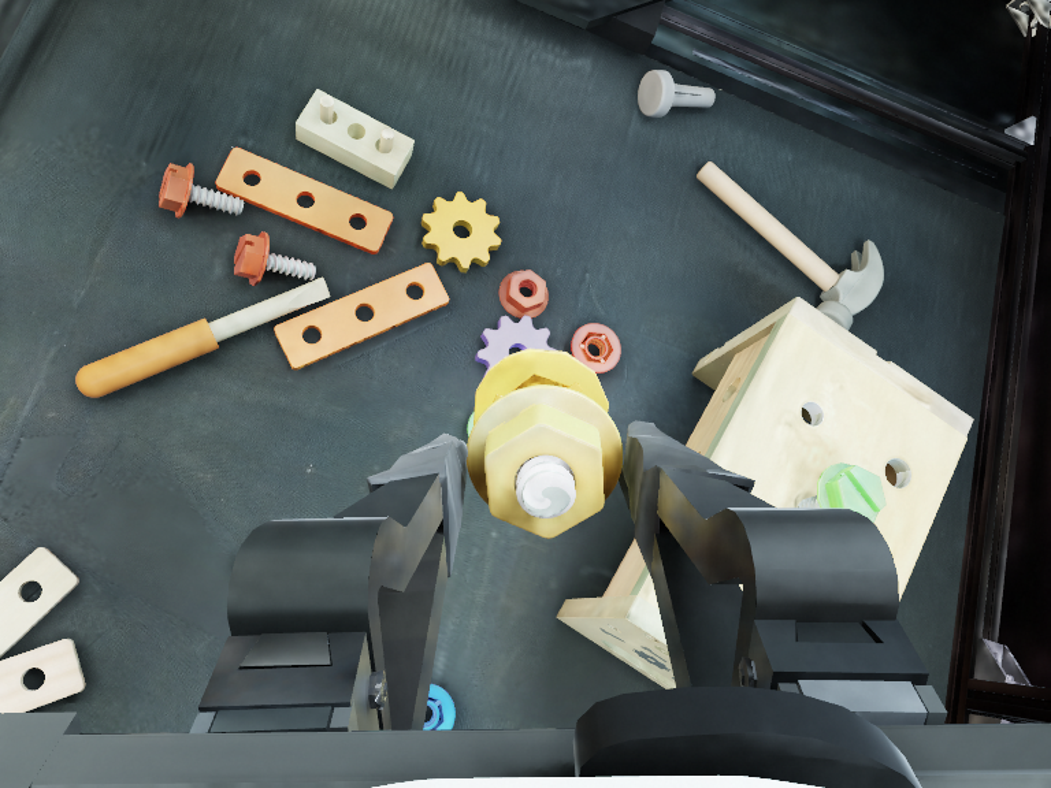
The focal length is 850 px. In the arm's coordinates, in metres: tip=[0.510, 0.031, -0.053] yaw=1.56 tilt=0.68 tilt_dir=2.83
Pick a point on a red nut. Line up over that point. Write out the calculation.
Red nut: pixel (606, 364)
Spot straight below the gripper: (535, 455)
Error right in the picture: about 0.131 m
Error up in the picture: about 0.120 m
Picture right, in the arm's axes = (cos(yaw), sin(yaw)) = (cos(1.56), sin(1.56)) = (0.011, 1.000)
Picture up, in the arm's axes = (-sin(yaw), cos(yaw)) = (-1.000, 0.011)
Move = error right * picture right + error up * picture up = 0.131 * (0.011, 1.000) + 0.120 * (-1.000, 0.011) = (-0.119, 0.132) m
Target = tip + move = (0.510, 0.031) + (-0.119, 0.132) = (0.391, 0.163) m
Length of the move = sqrt((-0.119)^2 + 0.132^2) = 0.178 m
Already lined up (within 0.02 m)? 0.178 >= 0.02, so no
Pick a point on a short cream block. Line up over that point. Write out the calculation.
Short cream block: pixel (316, 130)
Spot straight below the gripper: (535, 455)
Error right in the picture: about -0.066 m
Error up in the picture: about 0.261 m
Picture right, in the arm's axes = (cos(yaw), sin(yaw)) = (cos(1.56), sin(1.56)) = (0.011, 1.000)
Picture up, in the arm's axes = (-sin(yaw), cos(yaw)) = (-1.000, 0.011)
Move = error right * picture right + error up * picture up = -0.066 * (0.011, 1.000) + 0.261 * (-1.000, 0.011) = (-0.262, -0.063) m
Target = tip + move = (0.510, 0.031) + (-0.262, -0.063) = (0.248, -0.032) m
Length of the move = sqrt((-0.262)^2 + (-0.063)^2) = 0.269 m
Already lined up (within 0.02 m)? 0.269 >= 0.02, so no
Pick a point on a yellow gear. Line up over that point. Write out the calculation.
Yellow gear: pixel (476, 215)
Spot straight below the gripper: (535, 455)
Error right in the picture: about 0.042 m (measured in the arm's xy plane; from this camera angle, the point appears left of the landing spot)
Error up in the picture: about 0.220 m
Picture right, in the arm's axes = (cos(yaw), sin(yaw)) = (cos(1.56), sin(1.56)) = (0.011, 1.000)
Picture up, in the arm's axes = (-sin(yaw), cos(yaw)) = (-1.000, 0.011)
Move = error right * picture right + error up * picture up = 0.042 * (0.011, 1.000) + 0.220 * (-1.000, 0.011) = (-0.220, 0.044) m
Target = tip + move = (0.510, 0.031) + (-0.220, 0.044) = (0.290, 0.075) m
Length of the move = sqrt((-0.220)^2 + 0.044^2) = 0.224 m
Already lined up (within 0.02 m)? 0.224 >= 0.02, so no
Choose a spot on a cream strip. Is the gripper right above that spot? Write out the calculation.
Cream strip: pixel (14, 621)
Spot straight below the gripper: (535, 455)
Error right in the picture: about -0.205 m
Error up in the picture: about -0.044 m
Picture right, in the arm's axes = (cos(yaw), sin(yaw)) = (cos(1.56), sin(1.56)) = (0.011, 1.000)
Picture up, in the arm's axes = (-sin(yaw), cos(yaw)) = (-1.000, 0.011)
Move = error right * picture right + error up * picture up = -0.205 * (0.011, 1.000) + (-0.044) * (-1.000, 0.011) = (0.042, -0.205) m
Target = tip + move = (0.510, 0.031) + (0.042, -0.205) = (0.552, -0.174) m
Length of the move = sqrt(0.042^2 + (-0.205)^2) = 0.209 m
Lined up (within 0.02 m)? 0.209 >= 0.02, so no
